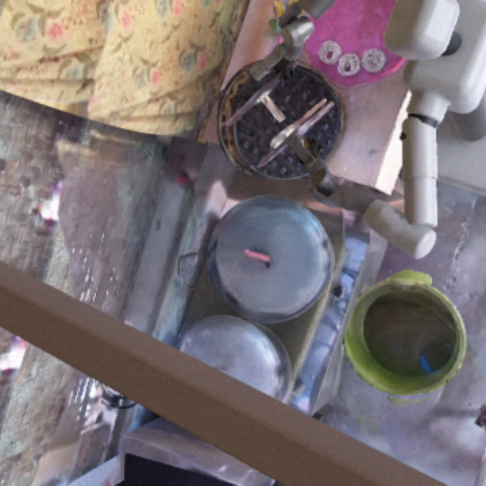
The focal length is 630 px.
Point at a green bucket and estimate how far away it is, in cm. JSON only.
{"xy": [425, 330], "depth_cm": 275.6}
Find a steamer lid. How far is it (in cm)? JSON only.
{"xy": [288, 267], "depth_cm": 227.9}
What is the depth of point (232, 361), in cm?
236.3
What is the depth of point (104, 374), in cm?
71.0
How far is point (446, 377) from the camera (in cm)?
253.8
